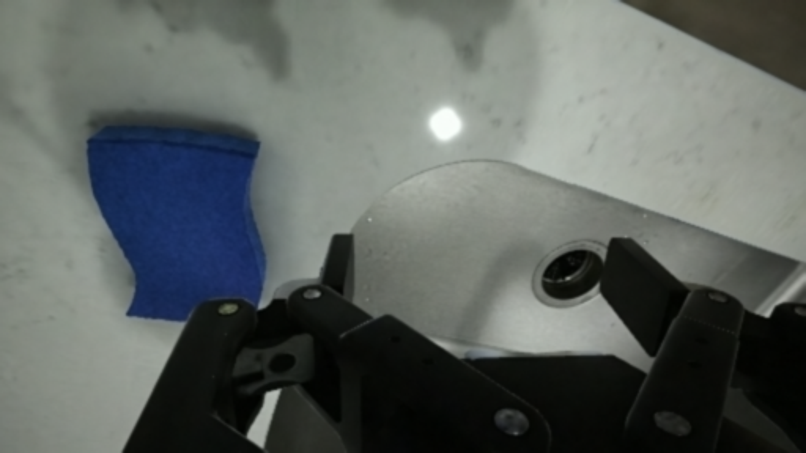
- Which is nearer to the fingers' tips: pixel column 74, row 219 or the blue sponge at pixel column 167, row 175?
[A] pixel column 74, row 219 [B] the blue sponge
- B
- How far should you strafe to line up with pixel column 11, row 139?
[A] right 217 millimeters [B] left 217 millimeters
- B
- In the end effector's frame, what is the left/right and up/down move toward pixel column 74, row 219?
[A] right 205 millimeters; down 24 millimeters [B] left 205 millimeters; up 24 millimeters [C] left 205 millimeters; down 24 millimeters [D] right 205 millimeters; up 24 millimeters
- C
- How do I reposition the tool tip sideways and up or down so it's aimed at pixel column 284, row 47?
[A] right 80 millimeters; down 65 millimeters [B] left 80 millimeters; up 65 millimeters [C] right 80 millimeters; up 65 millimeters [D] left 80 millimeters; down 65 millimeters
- B
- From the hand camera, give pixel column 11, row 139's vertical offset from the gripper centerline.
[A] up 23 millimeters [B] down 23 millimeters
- A
